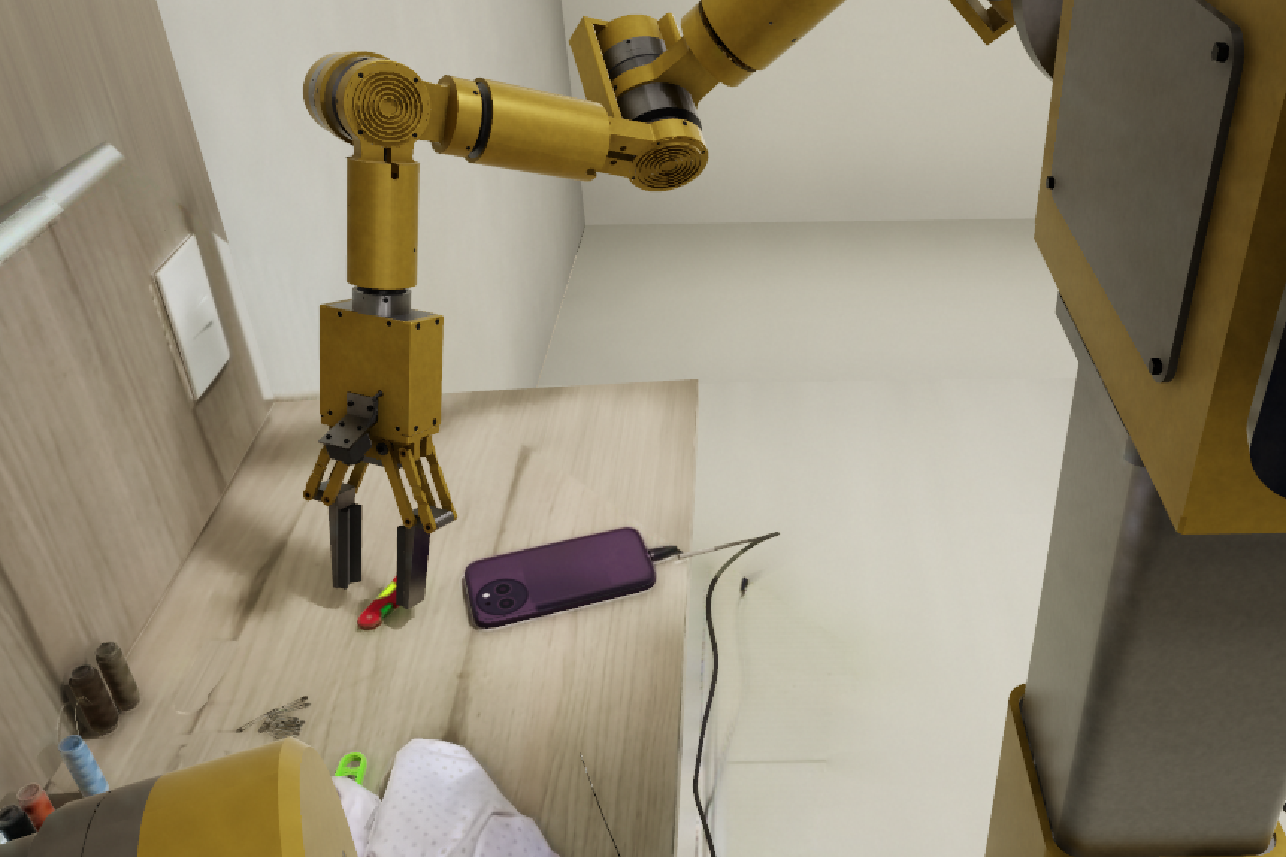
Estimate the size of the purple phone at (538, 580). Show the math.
True size ≈ 15.2 cm
Edge pixels: (467, 598), (648, 554)
Size in pixels = √((648 - 467)² + (598 - 554)²) = 186 px
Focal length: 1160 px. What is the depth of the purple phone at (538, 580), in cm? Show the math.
Depth = focal length × true size / size in pixels = 1160 × 15.2 / 186 = 94.8 cm
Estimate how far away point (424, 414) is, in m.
0.876
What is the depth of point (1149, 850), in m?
0.755
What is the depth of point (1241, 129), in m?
0.429
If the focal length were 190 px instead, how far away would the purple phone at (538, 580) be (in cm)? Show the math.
Depth = focal length × true size / size in pixels = 190 × 15.2 / 186 = 15.5 cm
